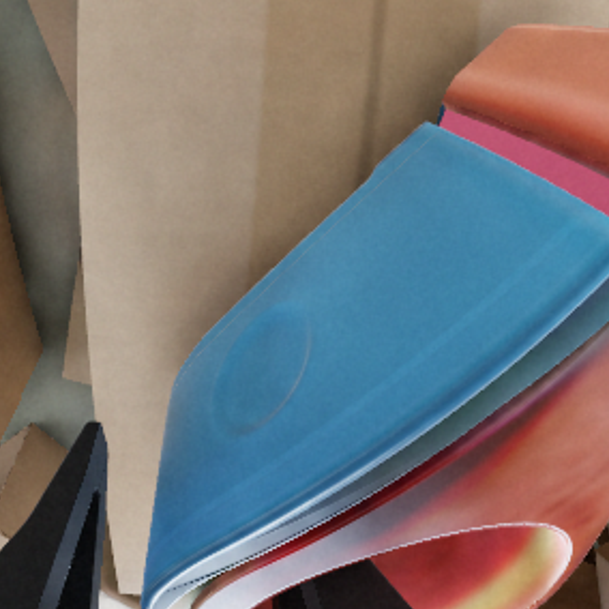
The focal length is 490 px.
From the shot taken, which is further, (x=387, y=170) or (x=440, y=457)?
(x=387, y=170)

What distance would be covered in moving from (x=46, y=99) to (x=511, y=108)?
312 millimetres

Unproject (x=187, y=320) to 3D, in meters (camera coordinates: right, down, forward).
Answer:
(-0.030, 0.004, 0.121)

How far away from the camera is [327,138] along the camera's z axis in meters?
0.104

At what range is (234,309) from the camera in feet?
0.343

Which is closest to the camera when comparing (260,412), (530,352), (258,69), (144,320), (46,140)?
(530,352)

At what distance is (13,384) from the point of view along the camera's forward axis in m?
0.307

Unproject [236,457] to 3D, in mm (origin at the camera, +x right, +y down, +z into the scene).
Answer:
(-9, 23, 69)

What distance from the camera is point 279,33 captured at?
9.2 cm

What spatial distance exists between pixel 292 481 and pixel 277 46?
0.084 m

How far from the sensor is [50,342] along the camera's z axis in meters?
0.368

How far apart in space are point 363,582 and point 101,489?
64 mm

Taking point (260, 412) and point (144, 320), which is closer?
point (260, 412)

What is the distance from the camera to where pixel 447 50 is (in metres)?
0.098

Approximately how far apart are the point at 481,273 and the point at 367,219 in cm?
3.2

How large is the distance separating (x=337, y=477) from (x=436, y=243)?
34mm

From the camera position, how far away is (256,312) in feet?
0.311

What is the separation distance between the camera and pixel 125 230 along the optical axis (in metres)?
0.108

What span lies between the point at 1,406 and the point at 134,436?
0.216 meters

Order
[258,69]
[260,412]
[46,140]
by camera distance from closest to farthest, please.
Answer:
[260,412] < [258,69] < [46,140]

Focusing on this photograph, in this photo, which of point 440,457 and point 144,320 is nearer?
point 440,457

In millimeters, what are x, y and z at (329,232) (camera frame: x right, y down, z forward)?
(5, -14, 93)

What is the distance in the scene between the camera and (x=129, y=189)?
10.3cm
